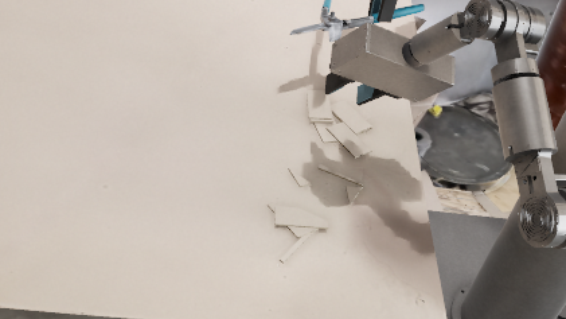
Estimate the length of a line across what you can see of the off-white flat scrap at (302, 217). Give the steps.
Physical size ≈ 6.7 cm
Endpoints: (274, 215), (322, 219)
Apparent size = √((322 − 274)² + (219 − 215)²) = 48 px
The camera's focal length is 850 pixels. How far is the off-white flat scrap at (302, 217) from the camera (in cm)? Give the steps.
Depth = focal length × physical size ÷ apparent size = 850 × 6.7 ÷ 48 = 118.6 cm
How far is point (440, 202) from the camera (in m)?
2.338
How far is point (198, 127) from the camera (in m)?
1.274
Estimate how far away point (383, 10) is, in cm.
138.7
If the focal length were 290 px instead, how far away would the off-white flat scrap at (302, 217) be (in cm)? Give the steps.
Depth = focal length × physical size ÷ apparent size = 290 × 6.7 ÷ 48 = 40.5 cm
